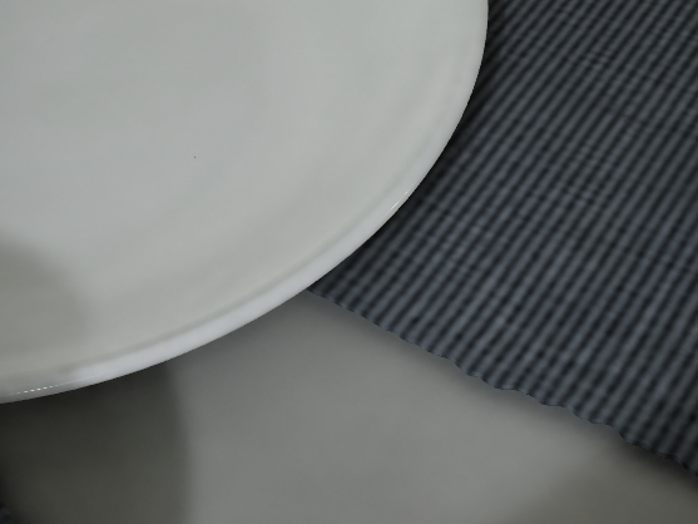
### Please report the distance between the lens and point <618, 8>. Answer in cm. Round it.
It's 29 cm away.

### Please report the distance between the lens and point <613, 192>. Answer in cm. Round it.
Close to 25 cm.

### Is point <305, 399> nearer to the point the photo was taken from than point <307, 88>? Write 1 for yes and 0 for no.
1

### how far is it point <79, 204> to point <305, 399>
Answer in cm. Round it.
About 7 cm apart.

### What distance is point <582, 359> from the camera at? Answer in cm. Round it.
Somewhere near 23 cm.

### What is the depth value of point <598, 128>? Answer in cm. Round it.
Roughly 26 cm from the viewpoint.

